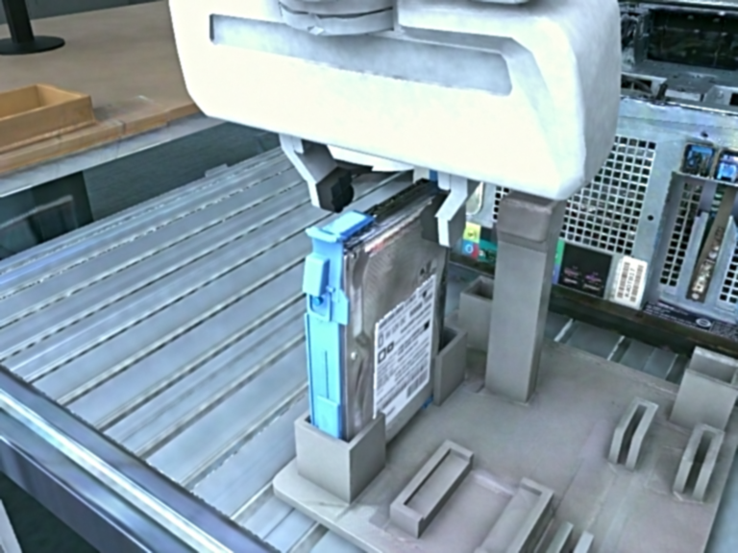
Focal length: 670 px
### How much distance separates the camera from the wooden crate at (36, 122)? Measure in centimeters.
Roughly 109.0 centimeters.

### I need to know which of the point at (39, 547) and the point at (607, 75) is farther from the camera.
The point at (39, 547).

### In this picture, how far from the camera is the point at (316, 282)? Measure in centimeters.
Roughly 29.9 centimeters.

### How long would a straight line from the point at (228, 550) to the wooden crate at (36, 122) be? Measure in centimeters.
Roughly 96.6 centimeters.

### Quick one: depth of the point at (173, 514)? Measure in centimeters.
Roughly 36.5 centimeters.

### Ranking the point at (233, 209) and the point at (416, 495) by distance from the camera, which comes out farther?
The point at (233, 209).

